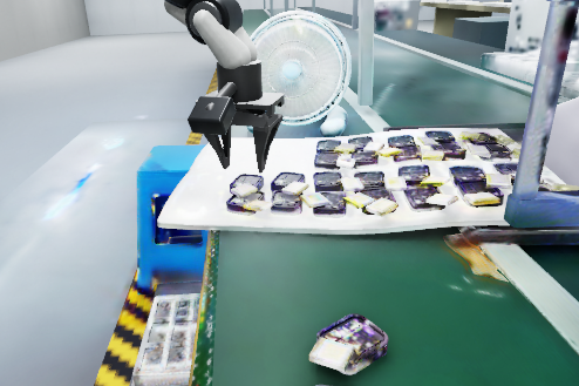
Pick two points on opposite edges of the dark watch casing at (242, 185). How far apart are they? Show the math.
Physical size: about 4.8 cm
Endpoints: (229, 185), (263, 185)
Size in the image = 263 - 229 = 34 px
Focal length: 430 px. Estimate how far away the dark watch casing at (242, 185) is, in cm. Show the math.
Depth = focal length * physical size / size in the image = 430 * 4.8 / 34 = 60.7 cm
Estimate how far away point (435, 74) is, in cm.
139.7
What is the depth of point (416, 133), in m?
0.745
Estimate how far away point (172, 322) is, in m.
1.338
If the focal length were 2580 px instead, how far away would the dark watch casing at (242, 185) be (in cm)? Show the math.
Depth = focal length * physical size / size in the image = 2580 * 4.8 / 34 = 364.2 cm
